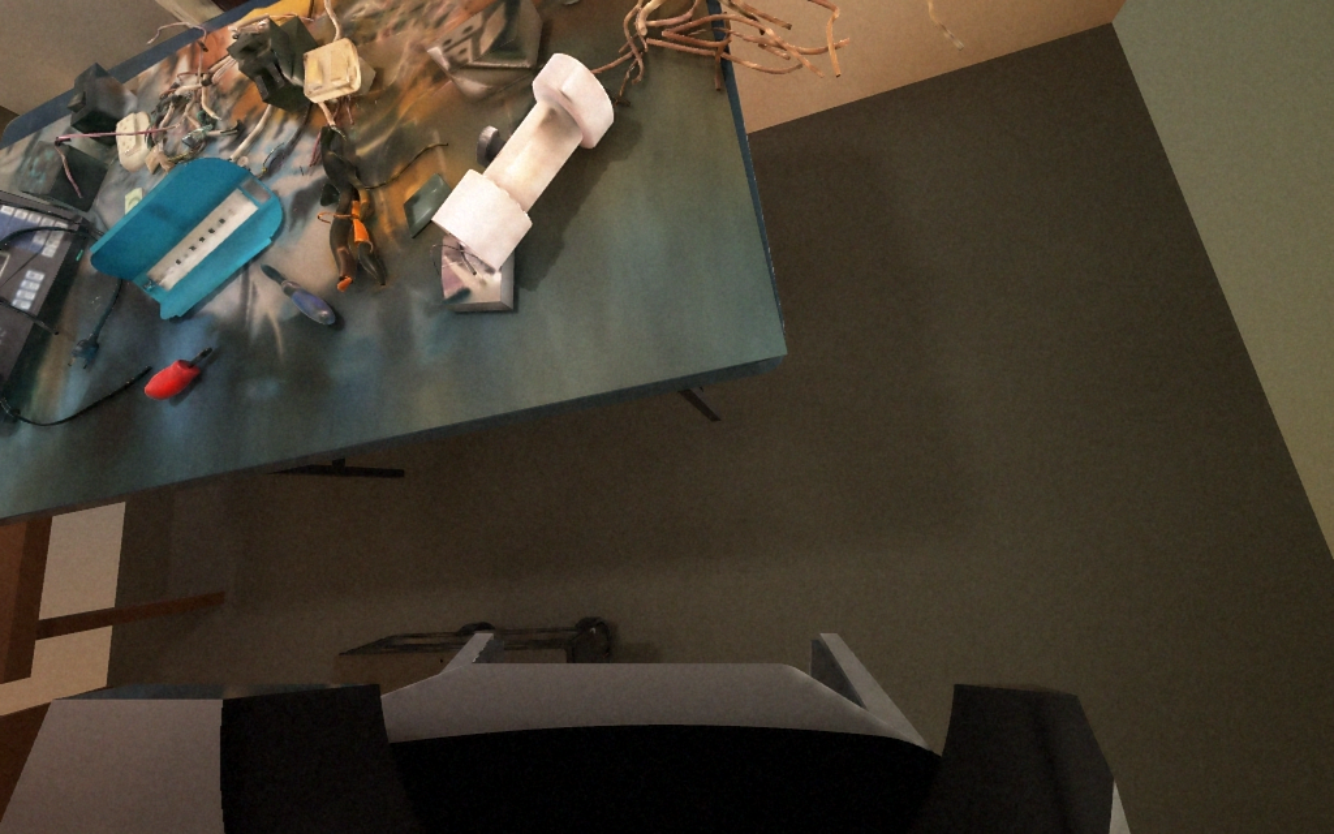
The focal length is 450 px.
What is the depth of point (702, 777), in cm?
2.8
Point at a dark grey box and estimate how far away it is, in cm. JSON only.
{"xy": [42, 163], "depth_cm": 68.9}
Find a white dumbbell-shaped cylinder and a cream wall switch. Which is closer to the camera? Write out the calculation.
White dumbbell-shaped cylinder: pixel (481, 213), depth ≈ 39.8 cm
Cream wall switch: pixel (331, 65), depth ≈ 54.5 cm
Compare the depths: 39.8 < 54.5
Answer: white dumbbell-shaped cylinder
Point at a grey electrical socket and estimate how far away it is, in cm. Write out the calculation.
Pixel: (486, 51)
Endpoints: (448, 78), (540, 19)
Apparent size = √((540 - 448)² + (78 - 19)²) = 109 px
True size ≈ 12.3 cm
Distance = focal length × true size / apparent size = 450 × 12.3 / 109 = 50.8 cm
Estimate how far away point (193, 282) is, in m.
0.60
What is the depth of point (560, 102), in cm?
40.6
